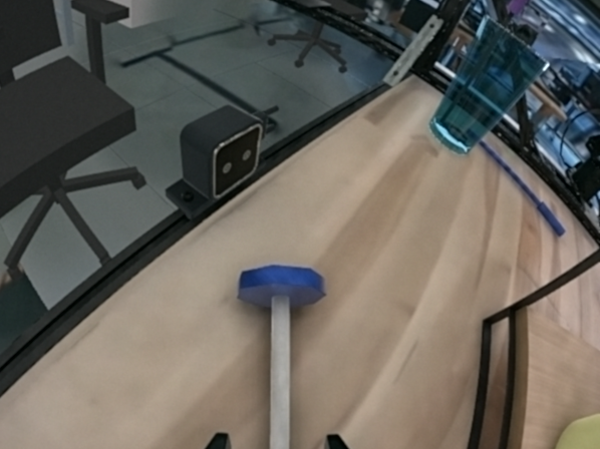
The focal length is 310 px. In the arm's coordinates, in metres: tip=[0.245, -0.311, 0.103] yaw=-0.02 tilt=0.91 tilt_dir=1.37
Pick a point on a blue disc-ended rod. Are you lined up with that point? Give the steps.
Blue disc-ended rod: pixel (273, 280)
Where the gripper would land if lowered straight down: (250, 433)
Error right in the picture ≈ 0.001 m
Error up in the picture ≈ 0.068 m
Picture right, in the arm's axes = (cos(yaw), sin(yaw)) = (cos(-0.02), sin(-0.02)) = (1.000, -0.020)
Picture up, in the arm's axes = (-sin(yaw), cos(yaw)) = (0.020, 1.000)
Move = error right × picture right + error up × picture up = 0.001 × (1.000, -0.020) + 0.068 × (0.020, 1.000) = (0.002, 0.068) m
Goal = tip + move = (0.245, -0.311) + (0.002, 0.068) = (0.247, -0.243) m
Length of the move = √(0.002² + 0.068²) = 0.068 m
Lined up (within 0.02 m)? 0.068 ≥ 0.02, so no
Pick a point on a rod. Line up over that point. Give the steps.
Rod: pixel (543, 211)
Where the gripper would land if lowered straight down: (250, 433)
Error right in the picture ≈ 0.384 m
Error up in the picture ≈ 0.208 m
Picture right, in the arm's axes = (cos(yaw), sin(yaw)) = (cos(-0.02), sin(-0.02)) = (1.000, -0.020)
Picture up, in the arm's axes = (-sin(yaw), cos(yaw)) = (0.020, 1.000)
Move = error right × picture right + error up × picture up = 0.384 × (1.000, -0.020) + 0.208 × (0.020, 1.000) = (0.388, 0.200) m
Goal = tip + move = (0.245, -0.311) + (0.388, 0.200) = (0.633, -0.111) m
Length of the move = √(0.388² + 0.200²) = 0.437 m
Already lined up (within 0.02 m)? 0.437 ≥ 0.02, so no
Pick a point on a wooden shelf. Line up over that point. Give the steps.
Wooden shelf: pixel (540, 394)
Where the gripper would land if lowered straight down: (250, 433)
Error right in the picture ≈ 0.177 m
Error up in the picture ≈ -0.004 m
Picture right, in the arm's axes = (cos(yaw), sin(yaw)) = (cos(-0.02), sin(-0.02)) = (1.000, -0.020)
Picture up, in the arm's axes = (-sin(yaw), cos(yaw)) = (0.020, 1.000)
Move = error right × picture right + error up × picture up = 0.177 × (1.000, -0.020) + (-0.004) × (0.020, 1.000) = (0.177, -0.008) m
Goal = tip + move = (0.245, -0.311) + (0.177, -0.008) = (0.422, -0.319) m
Length of the move = √(0.177² + (-0.008)²) = 0.177 m
Already lined up (within 0.02 m)? 0.177 ≥ 0.02, so no
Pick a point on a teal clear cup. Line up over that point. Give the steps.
Teal clear cup: pixel (486, 83)
Where the gripper would land if lowered straight down: (250, 433)
Error right in the picture ≈ 0.211 m
Error up in the picture ≈ 0.275 m
Picture right, in the arm's axes = (cos(yaw), sin(yaw)) = (cos(-0.02), sin(-0.02)) = (1.000, -0.020)
Picture up, in the arm's axes = (-sin(yaw), cos(yaw)) = (0.020, 1.000)
Move = error right × picture right + error up × picture up = 0.211 × (1.000, -0.020) + 0.275 × (0.020, 1.000) = (0.216, 0.271) m
Goal = tip + move = (0.245, -0.311) + (0.216, 0.271) = (0.461, -0.040) m
Length of the move = √(0.216² + 0.271²) = 0.347 m
Already lined up (within 0.02 m)? 0.347 ≥ 0.02, so no
